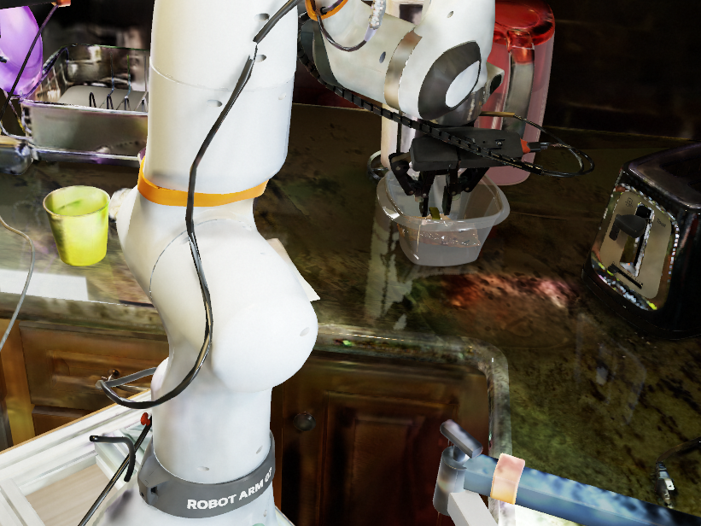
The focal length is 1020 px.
Which is farther from the spot the photo was taken from, the yellow green cup at (x=77, y=205) or the spot at (x=694, y=56)? Answer in a sentence.
=> Depth comparison of the yellow green cup at (x=77, y=205) and the spot at (x=694, y=56): the farther is the spot at (x=694, y=56).
Could you estimate how far the black toaster at (x=679, y=280) is from the camera? Answer in m. Answer in a sentence.
=> The camera sees the black toaster at (x=679, y=280) at a depth of 1.23 m.
Does the spot at (x=512, y=300) lie beyond 2.8 m of the camera?
=> no
Between the spot at (x=297, y=311) and the metal dish rack at (x=102, y=128), which is at greater depth? Answer in a sentence.
=> Seen from the camera, of the spot at (x=297, y=311) and the metal dish rack at (x=102, y=128) the further one is the metal dish rack at (x=102, y=128).
The spot at (x=476, y=59) — depth? Answer in m. Answer in a sentence.
=> From the lens, the spot at (x=476, y=59) is about 1.13 m away.
What's the 3D distance the black toaster at (x=679, y=280) to the yellow green cup at (x=77, y=205)? Answer in m. Answer in a sentence.
=> The direct distance between the black toaster at (x=679, y=280) and the yellow green cup at (x=77, y=205) works out to 0.78 m.
Which would the camera see as farther away: the spot at (x=565, y=359) or the spot at (x=232, y=90)? Answer in a sentence.
=> Comparing the spot at (x=565, y=359) with the spot at (x=232, y=90), the object at greater depth is the spot at (x=565, y=359).
How far from the camera would you say the spot at (x=332, y=138) is? Answer in m. Answer in a sentence.
=> The camera is separated from the spot at (x=332, y=138) by 1.69 m.
